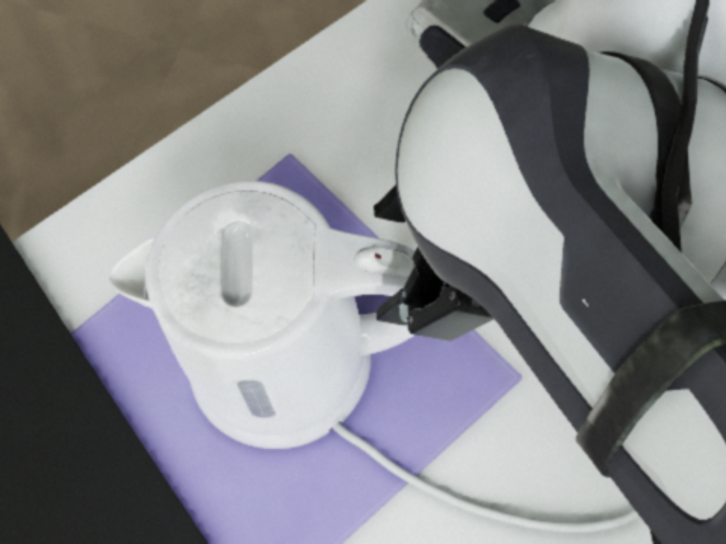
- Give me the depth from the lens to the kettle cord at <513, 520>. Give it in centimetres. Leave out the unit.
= 90.2
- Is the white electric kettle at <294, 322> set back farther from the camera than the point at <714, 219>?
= Yes
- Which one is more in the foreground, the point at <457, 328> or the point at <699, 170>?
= point at <699, 170>
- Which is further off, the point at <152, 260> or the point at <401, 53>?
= point at <401, 53>
